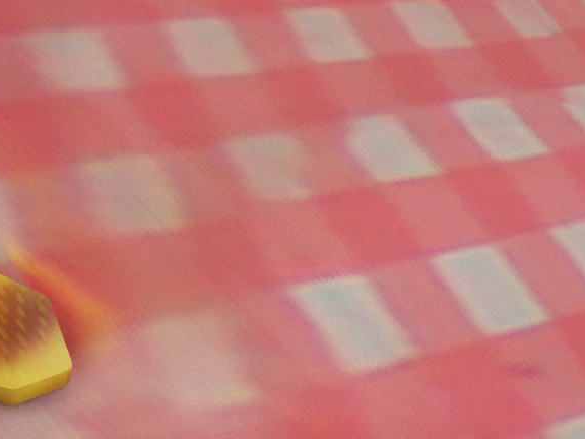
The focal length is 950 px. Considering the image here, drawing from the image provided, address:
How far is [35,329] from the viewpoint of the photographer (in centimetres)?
28.5

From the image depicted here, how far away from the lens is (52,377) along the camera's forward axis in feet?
0.906

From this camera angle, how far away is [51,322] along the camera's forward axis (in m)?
0.288

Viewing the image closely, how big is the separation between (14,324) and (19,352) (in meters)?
0.010

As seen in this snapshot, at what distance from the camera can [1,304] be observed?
0.288 meters

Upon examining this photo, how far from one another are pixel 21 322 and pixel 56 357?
0.053 feet

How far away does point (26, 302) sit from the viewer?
29.0cm

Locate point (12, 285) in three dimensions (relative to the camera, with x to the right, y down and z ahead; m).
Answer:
(-0.088, 0.021, 0.293)

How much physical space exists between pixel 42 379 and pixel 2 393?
0.012 meters

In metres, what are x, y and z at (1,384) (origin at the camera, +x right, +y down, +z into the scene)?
(-0.084, 0.048, 0.270)

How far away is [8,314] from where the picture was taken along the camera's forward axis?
0.938ft

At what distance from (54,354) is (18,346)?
0.035 ft

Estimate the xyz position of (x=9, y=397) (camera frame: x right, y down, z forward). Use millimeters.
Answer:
(-83, 52, 273)

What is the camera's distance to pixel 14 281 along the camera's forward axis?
0.294 m

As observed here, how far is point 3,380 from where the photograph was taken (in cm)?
27.1

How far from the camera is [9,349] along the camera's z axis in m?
0.278

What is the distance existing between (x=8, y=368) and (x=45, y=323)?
1.9 centimetres
